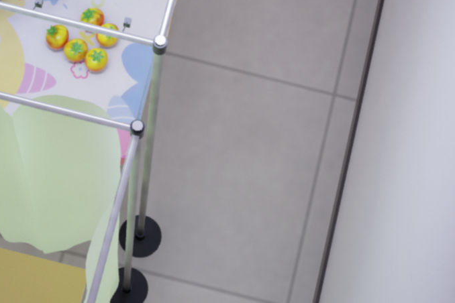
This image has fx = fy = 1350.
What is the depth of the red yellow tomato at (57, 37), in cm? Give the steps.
Real size ≈ 7.4 cm
Edges: (57, 24), (57, 49)
Size in the image = 49 − 24 = 25 px
Depth = focal length × real size / size in the image = 1350 × 7.4 / 25 = 399.6 cm
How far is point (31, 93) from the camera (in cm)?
407.9
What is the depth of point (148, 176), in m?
3.86
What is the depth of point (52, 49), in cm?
412.3
